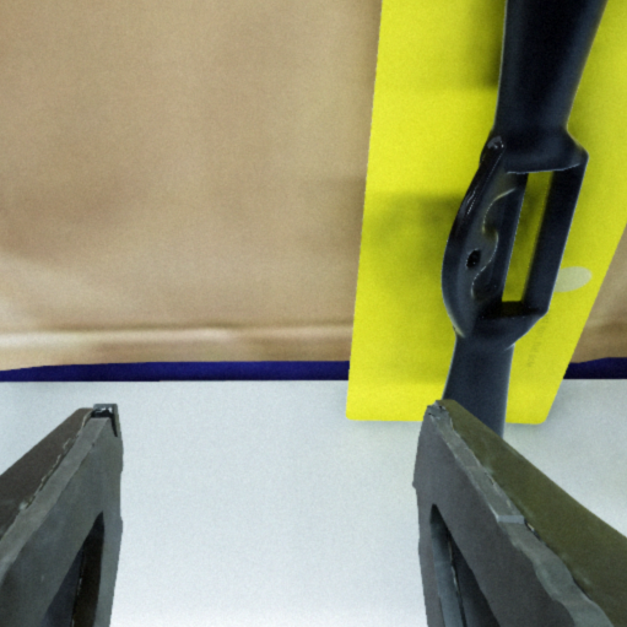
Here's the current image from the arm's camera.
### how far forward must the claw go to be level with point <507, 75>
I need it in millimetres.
91

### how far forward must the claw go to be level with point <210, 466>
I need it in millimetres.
110

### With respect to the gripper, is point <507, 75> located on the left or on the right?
right

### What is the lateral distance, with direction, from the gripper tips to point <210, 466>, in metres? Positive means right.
-0.022

